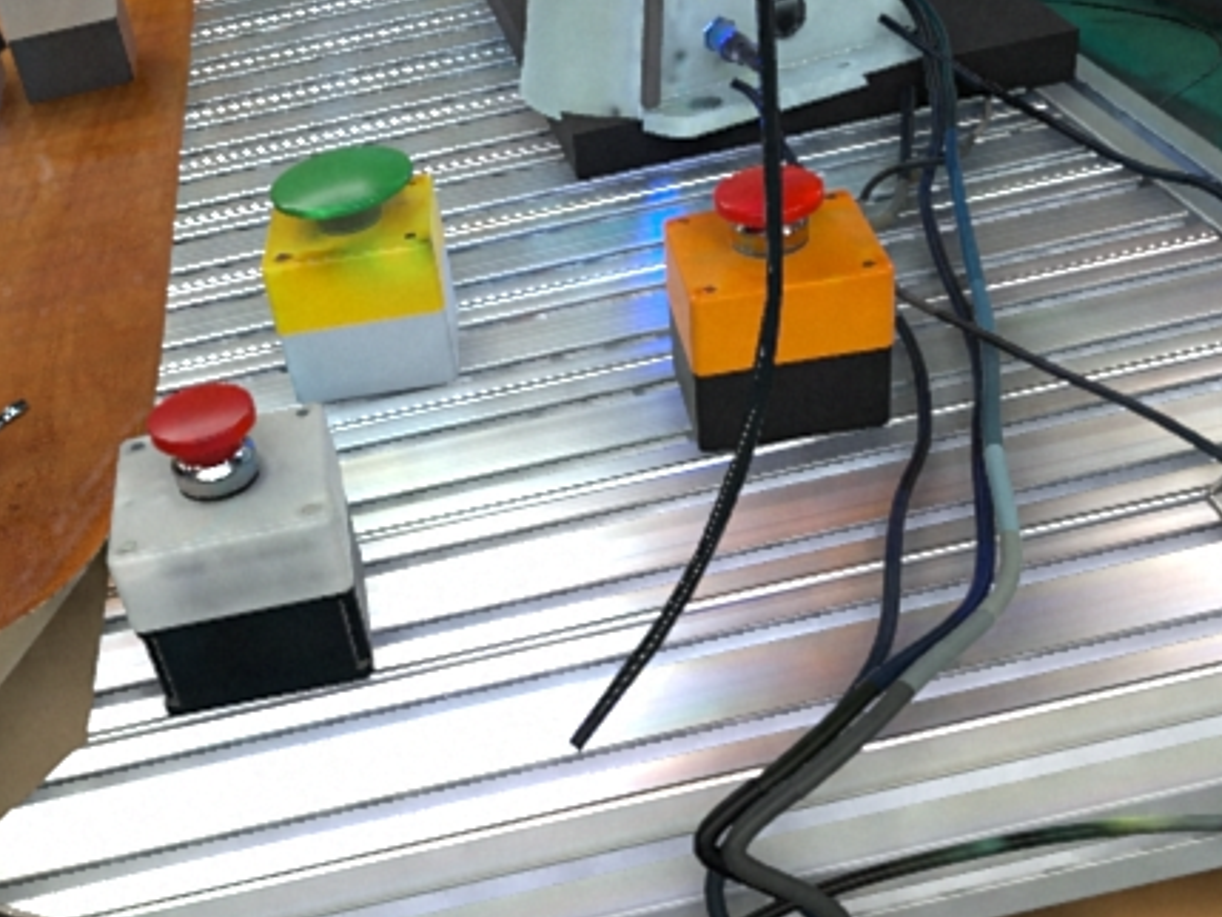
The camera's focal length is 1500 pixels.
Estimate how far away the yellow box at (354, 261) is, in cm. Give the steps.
Physical size ≈ 10.2 cm
Edges: (334, 151), (378, 392)
Size in pixels = √((378 − 334)² + (392 − 151)²) = 245 px
Depth = focal length × physical size ÷ size in pixels = 1500 × 10.2 ÷ 245 = 62.4 cm
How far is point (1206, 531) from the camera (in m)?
0.503
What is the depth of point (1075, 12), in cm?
95.2
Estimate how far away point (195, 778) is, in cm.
48.0
